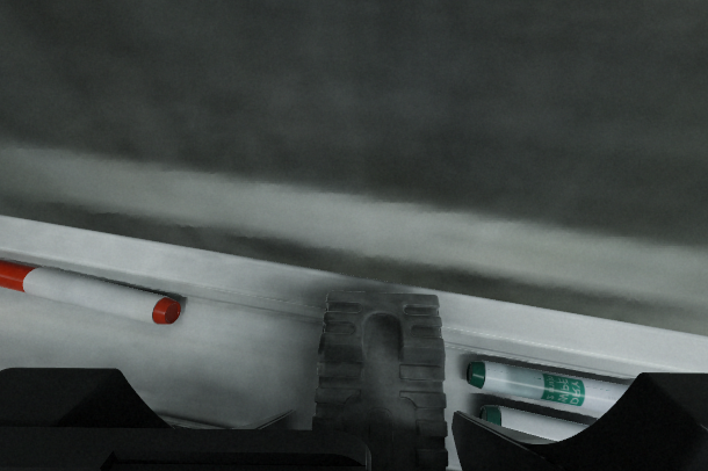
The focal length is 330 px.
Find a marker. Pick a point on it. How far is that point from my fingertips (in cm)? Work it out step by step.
Where the fingertips would meet: at (374, 418), depth: about 15.3 cm
Marker: at (132, 309), depth: about 19.7 cm
Ahead = object depth - fingertip depth = 19.7 - 15.3 = 4.4 cm
Right of the fingertips: about -14.5 cm
Down from the fingertips: about -4.6 cm
Straight-line distance = sqrt(ahead^2 + right^2 + down^2) = sqrt(4.4^2 + (-14.5)^2 + (-4.6)^2) = 15.8 cm
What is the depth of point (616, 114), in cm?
36.0
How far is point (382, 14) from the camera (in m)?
0.32
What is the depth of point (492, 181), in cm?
47.1
